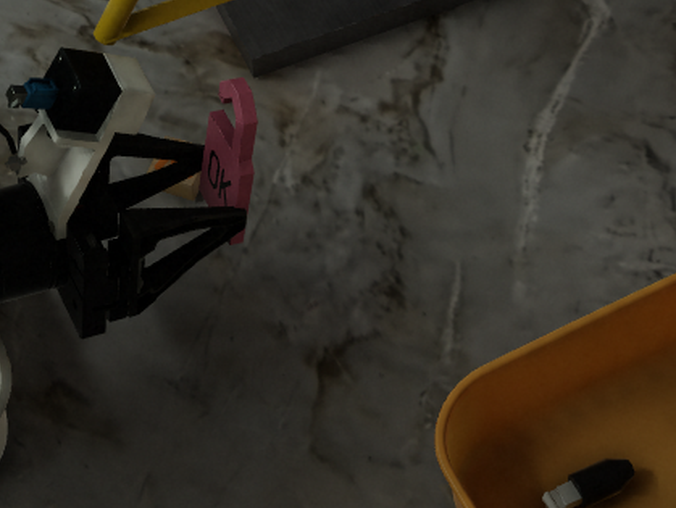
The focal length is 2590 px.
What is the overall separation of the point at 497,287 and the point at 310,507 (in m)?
0.171

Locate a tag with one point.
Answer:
[226,186]

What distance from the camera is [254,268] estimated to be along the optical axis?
1448mm

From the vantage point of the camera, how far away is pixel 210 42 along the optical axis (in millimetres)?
1541

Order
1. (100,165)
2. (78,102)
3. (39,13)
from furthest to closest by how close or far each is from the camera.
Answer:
(39,13) → (100,165) → (78,102)

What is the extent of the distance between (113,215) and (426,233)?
0.225 m

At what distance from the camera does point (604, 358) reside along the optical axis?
4.495ft

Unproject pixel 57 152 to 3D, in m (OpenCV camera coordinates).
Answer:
(-0.139, -0.050, 1.286)

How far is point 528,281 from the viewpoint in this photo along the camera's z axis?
4.715 feet

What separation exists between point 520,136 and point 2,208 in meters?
0.338

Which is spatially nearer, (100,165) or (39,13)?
(100,165)

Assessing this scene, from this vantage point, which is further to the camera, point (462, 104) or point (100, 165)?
point (462, 104)

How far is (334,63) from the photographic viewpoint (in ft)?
5.017

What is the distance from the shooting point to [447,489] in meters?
1.364

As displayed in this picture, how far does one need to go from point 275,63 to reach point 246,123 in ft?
0.714

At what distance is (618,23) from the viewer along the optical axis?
1540mm

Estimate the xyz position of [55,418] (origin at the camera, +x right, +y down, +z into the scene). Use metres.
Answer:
(-0.152, 0.088, 1.396)

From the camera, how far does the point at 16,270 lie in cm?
129.9
